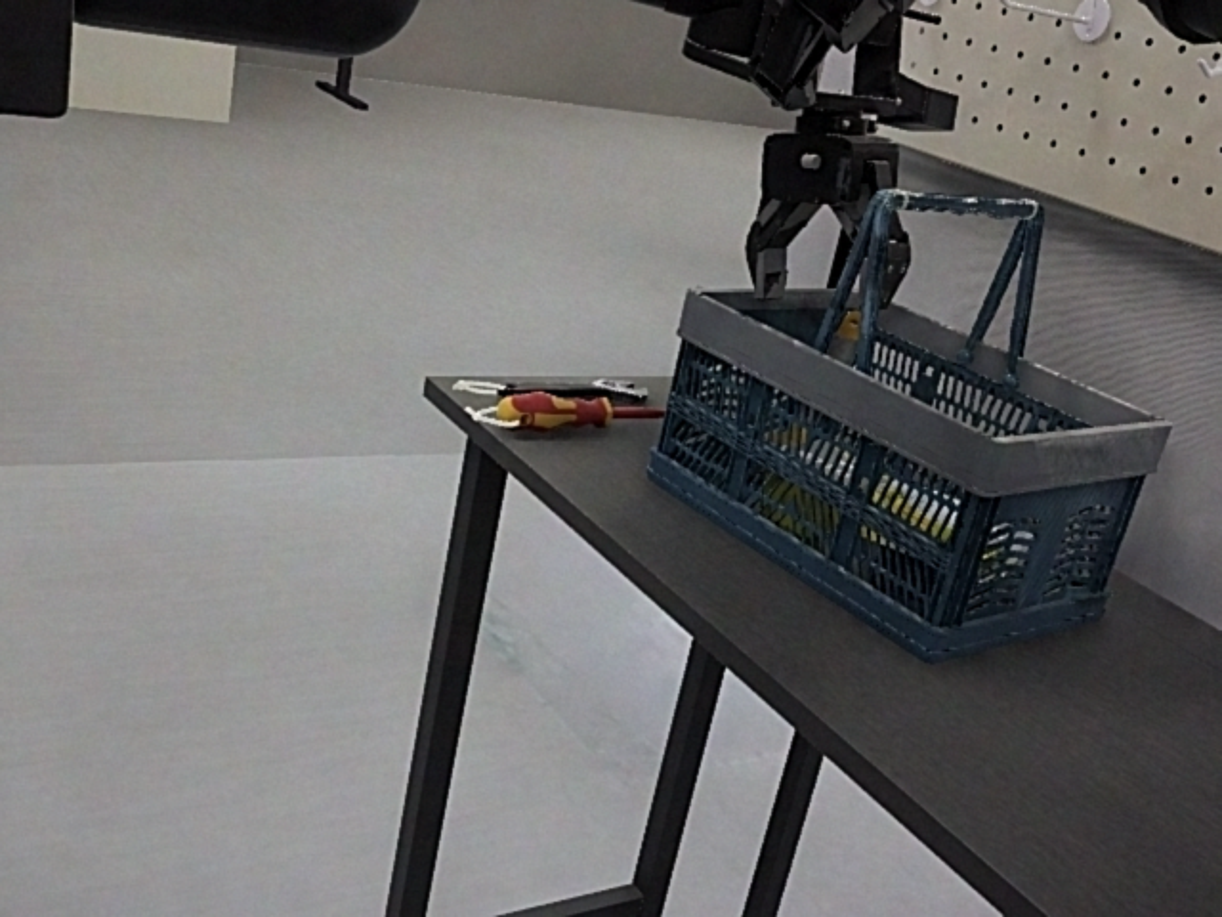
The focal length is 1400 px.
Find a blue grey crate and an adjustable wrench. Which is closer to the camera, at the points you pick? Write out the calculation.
Blue grey crate: pixel (1033, 488), depth: about 86.3 cm
Adjustable wrench: pixel (608, 390), depth: about 123.1 cm
Comparison: 86.3 < 123.1
Closer: blue grey crate
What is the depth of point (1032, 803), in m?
0.750
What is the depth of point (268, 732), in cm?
214.7
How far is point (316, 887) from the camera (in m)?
1.846
